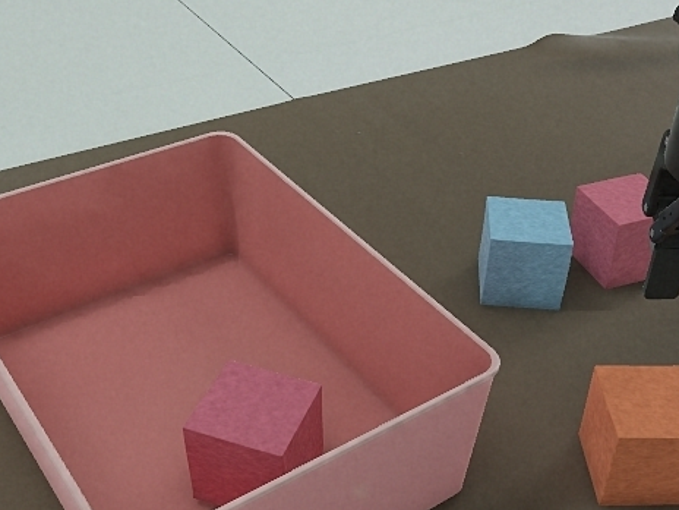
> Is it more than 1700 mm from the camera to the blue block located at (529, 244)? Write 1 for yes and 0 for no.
0
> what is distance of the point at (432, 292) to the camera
approximately 735 mm
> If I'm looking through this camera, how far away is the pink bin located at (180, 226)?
approximately 734 mm
